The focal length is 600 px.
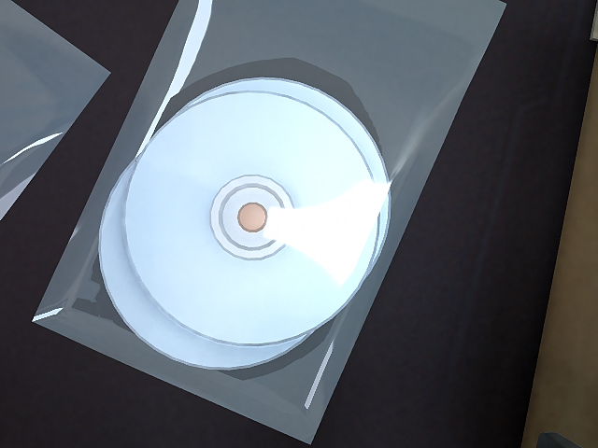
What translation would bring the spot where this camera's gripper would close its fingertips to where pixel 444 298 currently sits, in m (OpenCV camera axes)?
(0.052, -0.018, 0.078)

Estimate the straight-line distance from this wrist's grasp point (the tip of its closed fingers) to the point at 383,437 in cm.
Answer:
8.6

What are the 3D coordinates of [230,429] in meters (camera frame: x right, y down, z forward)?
(-0.020, 0.061, 0.180)

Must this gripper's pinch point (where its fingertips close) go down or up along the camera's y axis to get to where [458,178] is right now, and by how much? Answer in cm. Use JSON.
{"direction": "up", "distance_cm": 5.5}

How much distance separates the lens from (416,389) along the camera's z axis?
183 millimetres

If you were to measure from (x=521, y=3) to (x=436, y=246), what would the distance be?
81 millimetres

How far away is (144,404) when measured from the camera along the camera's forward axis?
0.179m

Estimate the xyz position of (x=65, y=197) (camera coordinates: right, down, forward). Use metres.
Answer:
(-0.069, -0.008, 0.179)

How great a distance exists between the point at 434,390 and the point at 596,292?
0.182ft

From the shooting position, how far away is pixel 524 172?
187 millimetres

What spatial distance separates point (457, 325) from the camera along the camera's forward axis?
0.185m

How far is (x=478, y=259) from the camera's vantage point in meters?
0.185

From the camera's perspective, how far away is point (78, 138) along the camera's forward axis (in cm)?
18.0

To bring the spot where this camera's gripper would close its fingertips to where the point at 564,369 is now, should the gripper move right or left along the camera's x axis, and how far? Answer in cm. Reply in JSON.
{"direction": "right", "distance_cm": 8.0}

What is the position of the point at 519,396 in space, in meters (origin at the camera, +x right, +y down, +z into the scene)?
(0.068, 0.053, 0.185)

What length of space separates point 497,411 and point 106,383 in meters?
0.118

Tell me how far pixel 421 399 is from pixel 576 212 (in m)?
0.072

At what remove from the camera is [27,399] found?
0.177 m

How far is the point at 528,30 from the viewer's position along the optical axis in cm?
18.8

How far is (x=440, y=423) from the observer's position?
18.4cm

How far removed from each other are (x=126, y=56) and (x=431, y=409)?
14.1cm

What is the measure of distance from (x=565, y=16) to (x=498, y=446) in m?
0.135
